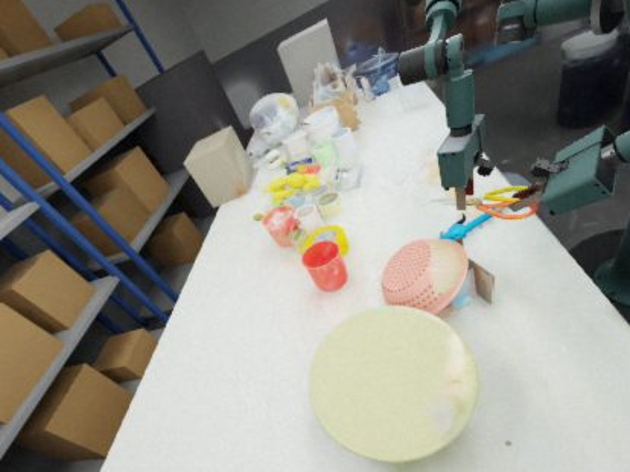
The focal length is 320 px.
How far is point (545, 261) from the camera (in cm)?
74.0
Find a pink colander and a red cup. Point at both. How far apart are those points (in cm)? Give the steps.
Pink colander: at (425, 268), depth ≈ 68.9 cm
Red cup: at (334, 265), depth ≈ 88.3 cm
Offset in the image plane ≈ 17.3 cm
Depth offset = 88.3 - 68.9 = 19.4 cm
Distance = √(offset in the image plane² + depth offset²) = √(17.3² + 19.4²) = 26.0 cm
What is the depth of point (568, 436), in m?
0.511
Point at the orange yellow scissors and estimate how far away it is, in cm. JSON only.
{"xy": [507, 201], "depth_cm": 64.9}
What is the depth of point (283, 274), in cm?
110.3
